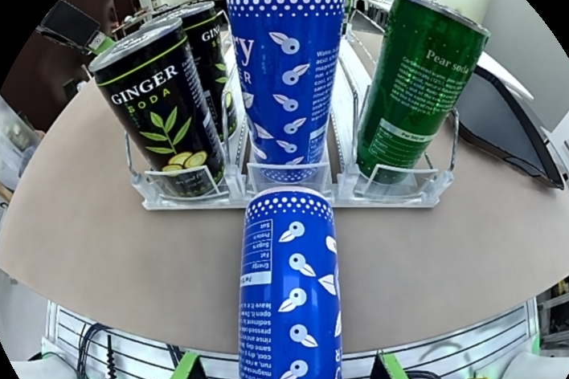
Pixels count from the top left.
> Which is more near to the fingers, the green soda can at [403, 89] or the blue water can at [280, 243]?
Pretty sure it's the blue water can.
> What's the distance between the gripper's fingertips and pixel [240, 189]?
My estimate: 106 mm.
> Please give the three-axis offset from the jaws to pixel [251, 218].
20 mm left, 70 mm up and 25 mm forward, gripper frame.
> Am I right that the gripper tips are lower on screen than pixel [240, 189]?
Yes.
